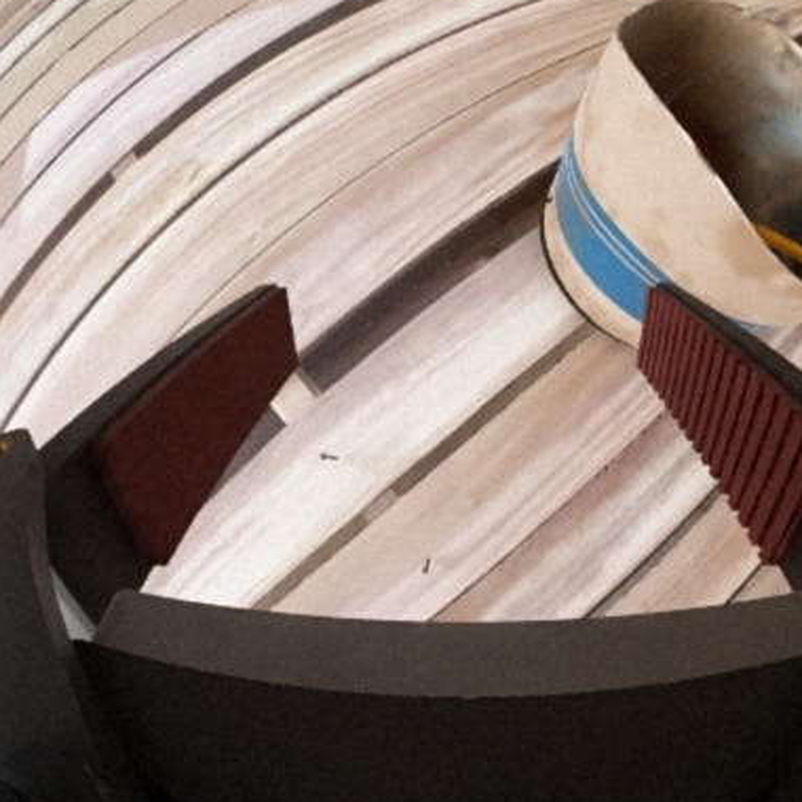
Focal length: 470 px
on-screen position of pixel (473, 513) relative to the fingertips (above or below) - below
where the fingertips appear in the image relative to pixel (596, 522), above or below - above
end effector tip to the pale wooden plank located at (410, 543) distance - 0.18 m
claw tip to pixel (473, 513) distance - 0.18 m
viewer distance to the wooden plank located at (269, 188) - 0.26 m
